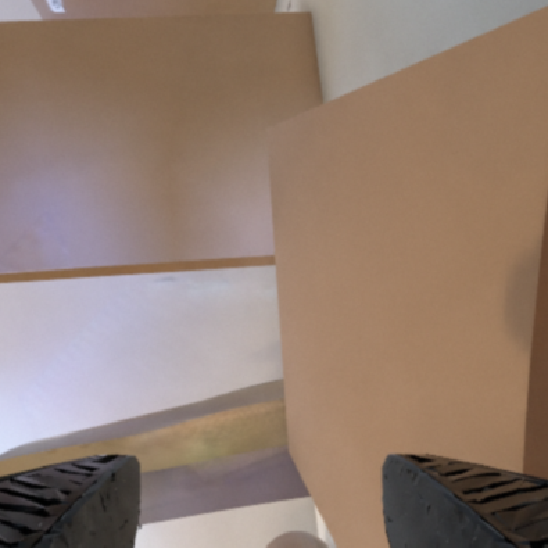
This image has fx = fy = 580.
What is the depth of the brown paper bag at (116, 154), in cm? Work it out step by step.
Real size ≈ 21.5 cm
Edge pixels: (112, 18), (120, 274)
Size in the image = √((120 - 112)² + (274 - 18)²) = 256 px
Depth = focal length · real size / size in the image = 580 · 21.5 / 256 = 48.7 cm
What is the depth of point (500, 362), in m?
0.112
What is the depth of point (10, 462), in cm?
38.9
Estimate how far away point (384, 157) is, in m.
0.172
